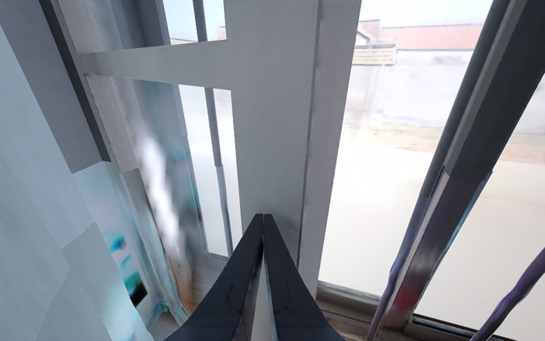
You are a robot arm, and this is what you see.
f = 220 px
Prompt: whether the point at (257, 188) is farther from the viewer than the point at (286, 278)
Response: yes

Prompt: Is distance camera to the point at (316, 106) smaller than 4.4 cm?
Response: no

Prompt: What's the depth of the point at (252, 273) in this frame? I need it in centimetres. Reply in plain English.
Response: The camera is 8.1 cm from the point at (252, 273).

